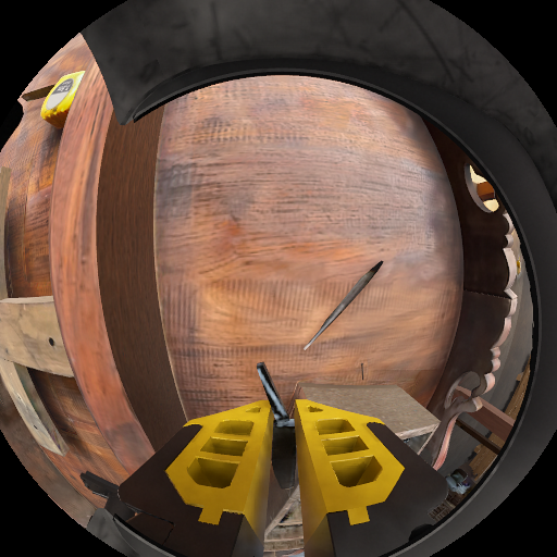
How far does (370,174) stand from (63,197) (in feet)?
0.909

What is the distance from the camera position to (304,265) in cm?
20.6

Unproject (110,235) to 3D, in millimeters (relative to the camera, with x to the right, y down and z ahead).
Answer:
(-109, -28, 110)

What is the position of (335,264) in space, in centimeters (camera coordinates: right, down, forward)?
(5.7, -1.3, 21.1)

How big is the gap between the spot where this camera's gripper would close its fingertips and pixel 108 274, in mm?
127

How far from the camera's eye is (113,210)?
0.112 meters

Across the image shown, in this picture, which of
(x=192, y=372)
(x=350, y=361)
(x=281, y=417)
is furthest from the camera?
(x=350, y=361)

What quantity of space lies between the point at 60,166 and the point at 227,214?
15.2cm

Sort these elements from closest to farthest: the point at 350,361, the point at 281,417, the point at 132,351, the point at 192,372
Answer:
the point at 281,417, the point at 132,351, the point at 192,372, the point at 350,361

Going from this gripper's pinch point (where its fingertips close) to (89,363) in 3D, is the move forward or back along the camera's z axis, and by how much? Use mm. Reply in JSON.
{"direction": "forward", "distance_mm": 18}

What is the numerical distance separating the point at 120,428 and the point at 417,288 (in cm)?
33.5

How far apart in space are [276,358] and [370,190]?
0.666 feet

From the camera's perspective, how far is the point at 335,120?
193 mm

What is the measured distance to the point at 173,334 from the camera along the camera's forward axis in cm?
19.4

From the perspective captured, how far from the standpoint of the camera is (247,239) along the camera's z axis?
0.195 meters

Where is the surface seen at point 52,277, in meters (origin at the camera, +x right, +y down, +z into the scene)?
(-0.153, 0.000, 0.091)

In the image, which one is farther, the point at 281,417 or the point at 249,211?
the point at 249,211

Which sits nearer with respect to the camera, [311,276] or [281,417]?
[281,417]

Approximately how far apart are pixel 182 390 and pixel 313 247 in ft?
0.678

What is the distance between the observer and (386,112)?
200mm

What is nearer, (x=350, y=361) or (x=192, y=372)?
(x=192, y=372)

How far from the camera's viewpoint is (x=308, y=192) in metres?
0.198

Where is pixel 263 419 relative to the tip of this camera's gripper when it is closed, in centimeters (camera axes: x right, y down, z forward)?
(-0.7, -1.0, -2.1)

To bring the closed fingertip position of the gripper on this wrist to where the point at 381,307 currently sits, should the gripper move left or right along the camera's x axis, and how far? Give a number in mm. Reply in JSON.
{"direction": "right", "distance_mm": 113}

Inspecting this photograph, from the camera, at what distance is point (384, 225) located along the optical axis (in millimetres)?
215

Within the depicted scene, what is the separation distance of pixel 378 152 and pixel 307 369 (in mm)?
257

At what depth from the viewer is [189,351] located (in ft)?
0.653
